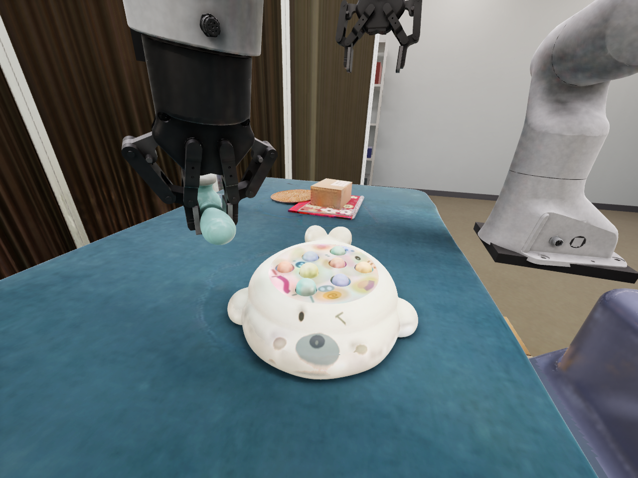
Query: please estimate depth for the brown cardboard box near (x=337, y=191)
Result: ~66.4 cm.
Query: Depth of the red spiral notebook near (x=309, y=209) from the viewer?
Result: ~67.1 cm.
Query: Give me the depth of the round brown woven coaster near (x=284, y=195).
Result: ~79.9 cm.
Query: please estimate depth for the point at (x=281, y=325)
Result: ~25.4 cm.
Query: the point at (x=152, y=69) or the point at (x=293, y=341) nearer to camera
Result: The point at (x=152, y=69).
